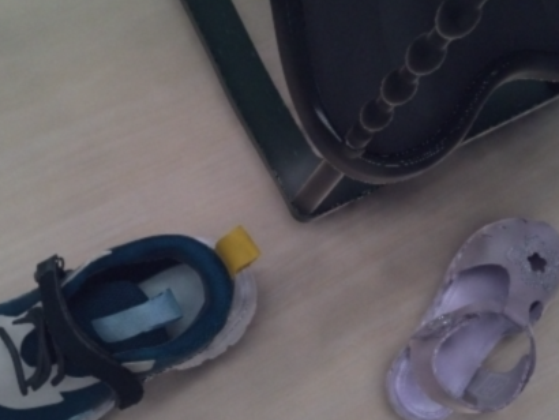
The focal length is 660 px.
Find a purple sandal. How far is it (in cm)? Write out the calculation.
Position in the image: (525, 269)
Edges: (435, 296), (535, 355)
Size in pixels = sqrt((535 - 435)^2 + (355 - 296)^2) = 116 px
True size: about 8.2 cm
Depth = focal length * true size / size in pixels = 660 * 8.2 / 116 = 46.7 cm
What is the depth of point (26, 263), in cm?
44.4
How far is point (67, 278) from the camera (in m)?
0.36
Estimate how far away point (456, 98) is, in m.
0.41
